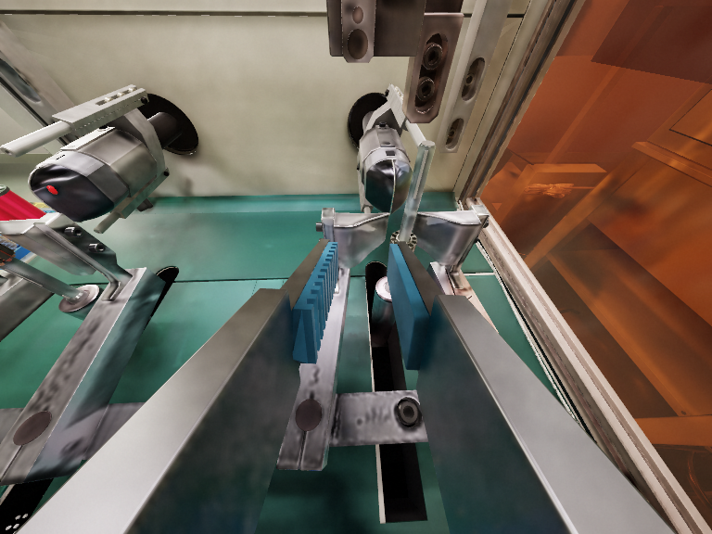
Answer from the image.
* **the spindle at (81, 296) compared to the surface at (371, 276), nearer:** The spindle at (81, 296)
* **camera-to-surface at (225, 65) distance:** 228 mm
* **the surface at (176, 206) distance from lens:** 346 mm
